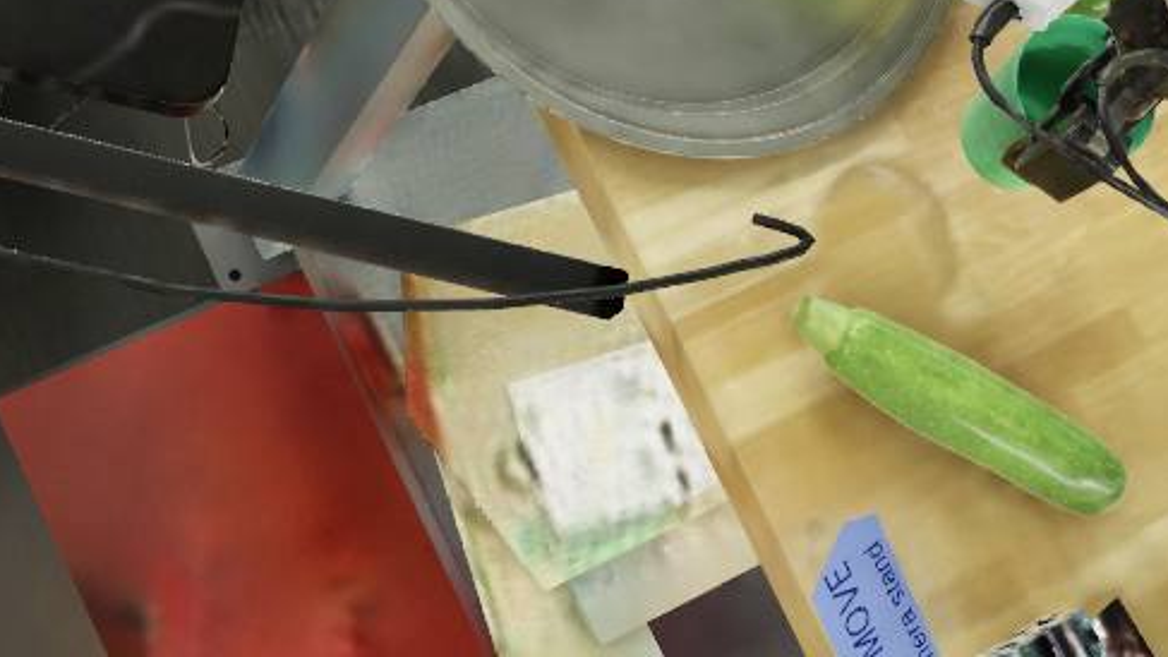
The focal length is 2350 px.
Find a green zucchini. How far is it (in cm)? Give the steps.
Pixel: (859, 358)
Endpoints: (791, 314), (1124, 492)
Size in pixels = sqrt((1124 - 791)**2 + (492 - 314)**2) = 378 px
Physical size ~ 19.0 cm
Distance from the camera = focal length * physical size / size in pixels = 2350 * 19.0 / 378 = 118.1 cm
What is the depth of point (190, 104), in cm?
110.1
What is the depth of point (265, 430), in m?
1.837
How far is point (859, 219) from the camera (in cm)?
119.7
